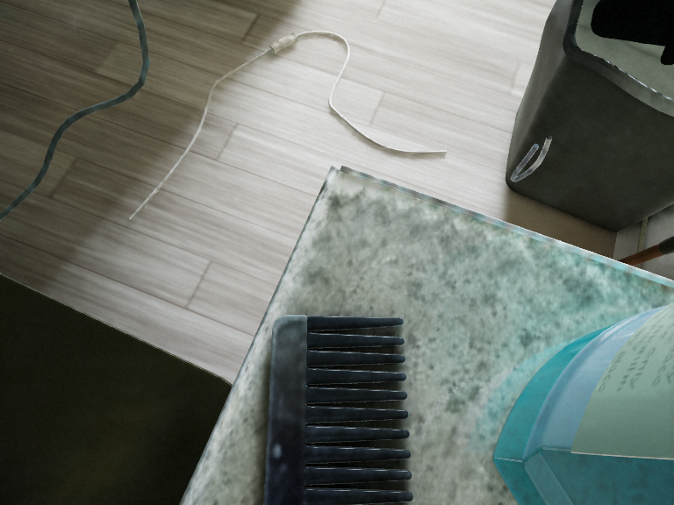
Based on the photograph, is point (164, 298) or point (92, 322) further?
point (164, 298)

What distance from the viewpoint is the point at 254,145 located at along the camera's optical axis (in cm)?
121.9

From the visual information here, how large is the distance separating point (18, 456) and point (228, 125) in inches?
41.51

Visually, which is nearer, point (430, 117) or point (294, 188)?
point (294, 188)

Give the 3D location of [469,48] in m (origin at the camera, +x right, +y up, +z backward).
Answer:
(0.387, 0.593, -1.363)

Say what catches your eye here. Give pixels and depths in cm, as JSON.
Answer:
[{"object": "black comb", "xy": [292, 336], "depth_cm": 21.3}]

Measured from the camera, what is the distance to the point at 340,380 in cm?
20.8

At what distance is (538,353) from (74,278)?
3.611 feet

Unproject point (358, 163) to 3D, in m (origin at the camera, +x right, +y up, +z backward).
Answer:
(0.055, 0.230, -1.209)

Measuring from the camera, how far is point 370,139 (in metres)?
1.227

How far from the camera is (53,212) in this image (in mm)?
1131

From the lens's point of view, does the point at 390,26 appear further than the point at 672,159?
Yes

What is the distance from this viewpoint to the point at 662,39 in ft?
2.003

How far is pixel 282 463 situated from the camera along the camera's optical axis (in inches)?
7.64

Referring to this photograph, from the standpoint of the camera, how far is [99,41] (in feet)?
4.357

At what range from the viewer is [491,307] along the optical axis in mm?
228

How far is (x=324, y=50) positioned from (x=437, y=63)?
32.6 centimetres

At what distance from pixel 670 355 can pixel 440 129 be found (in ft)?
3.947
